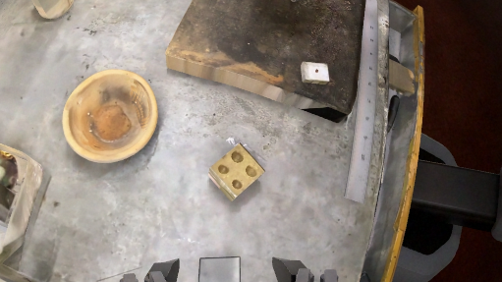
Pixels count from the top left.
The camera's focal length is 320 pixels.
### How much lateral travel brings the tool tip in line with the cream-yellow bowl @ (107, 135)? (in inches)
left 4.7

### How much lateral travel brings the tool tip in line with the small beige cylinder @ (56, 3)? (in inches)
left 8.2

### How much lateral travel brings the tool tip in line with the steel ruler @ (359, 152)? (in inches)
right 6.1

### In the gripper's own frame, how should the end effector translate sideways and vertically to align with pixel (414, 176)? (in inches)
right 13.9, up 2.2

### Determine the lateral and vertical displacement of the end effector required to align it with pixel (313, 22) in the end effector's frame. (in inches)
right 4.4, up 9.7

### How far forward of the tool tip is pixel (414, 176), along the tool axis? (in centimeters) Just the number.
26.8

